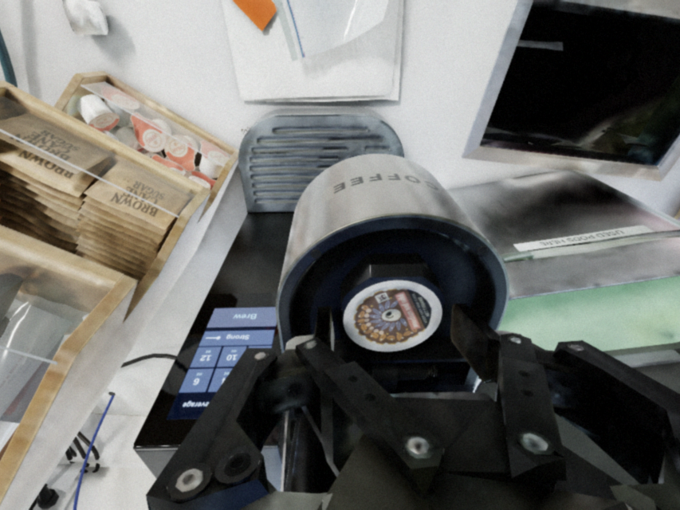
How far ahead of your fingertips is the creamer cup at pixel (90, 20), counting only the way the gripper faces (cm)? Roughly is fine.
19 cm.

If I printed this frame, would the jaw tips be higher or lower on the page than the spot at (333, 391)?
Higher.

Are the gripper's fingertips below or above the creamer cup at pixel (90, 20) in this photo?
Below.

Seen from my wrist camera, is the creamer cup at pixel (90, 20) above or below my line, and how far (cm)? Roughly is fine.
Up: 23 cm.

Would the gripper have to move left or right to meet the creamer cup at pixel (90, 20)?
Left.

